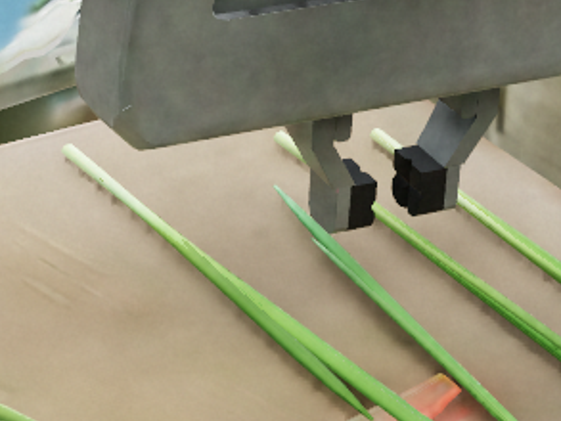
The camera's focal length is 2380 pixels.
**In this picture, how far from the camera is the spot at pixel (313, 211)? [cm] Round it.**
75

**Kindly provide the distance between the spot at pixel (345, 125) and the spot at pixel (313, 211). [cm] Round it.**
4

**From the spot at pixel (454, 98), how far is the spot at pixel (399, 228)? [cm] Round it.**
8

**From this vantage point, how far off is the spot at pixel (96, 10)? [cm] Round it.**
68

**The spot at pixel (313, 198) to the spot at pixel (96, 10), how far? [cm] Round it.**
11

